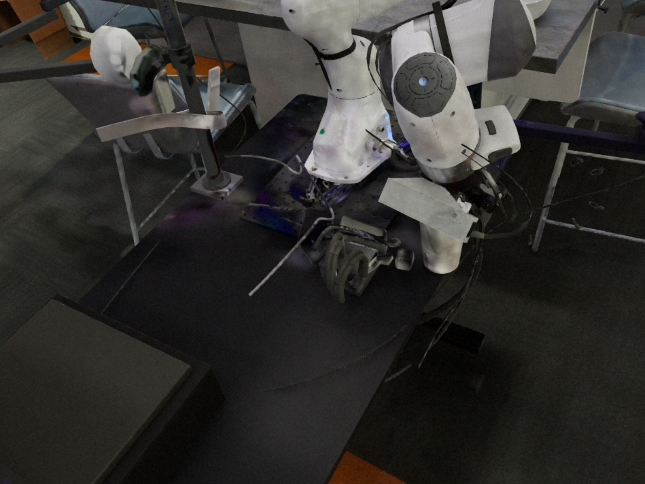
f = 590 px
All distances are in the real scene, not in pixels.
> Pixel (530,421) from pixel (640,292), distance?
0.66 m.
> Does pixel (508,456) appear deeper in the image than pixel (315,28)? (yes/no)
Yes.
> Between pixel (206,157) and pixel (499,57), which is at greater depth?
Pixel (206,157).
> Distance of pixel (640,292) from camera < 4 m? (yes/no)
Yes.
